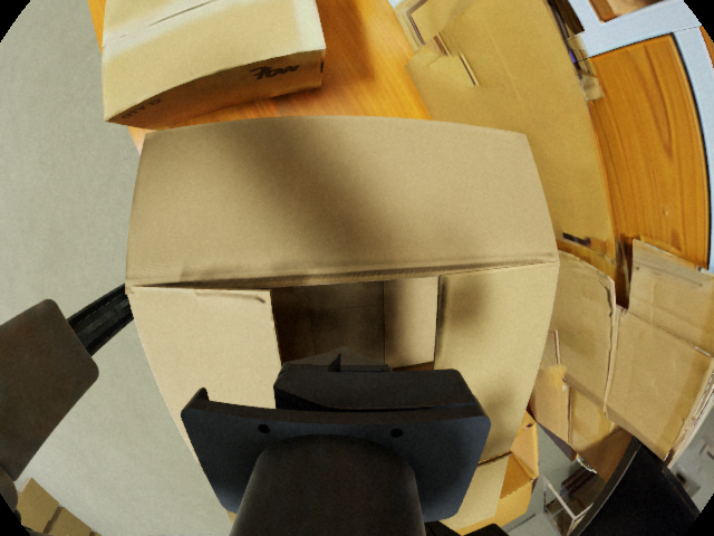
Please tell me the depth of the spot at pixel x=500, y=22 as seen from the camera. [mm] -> 214 mm
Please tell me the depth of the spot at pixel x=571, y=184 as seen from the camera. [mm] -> 257 mm
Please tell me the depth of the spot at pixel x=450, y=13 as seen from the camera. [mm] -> 298 mm
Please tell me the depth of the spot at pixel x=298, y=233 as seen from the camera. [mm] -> 216 mm
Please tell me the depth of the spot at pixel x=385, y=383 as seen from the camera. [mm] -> 97 mm
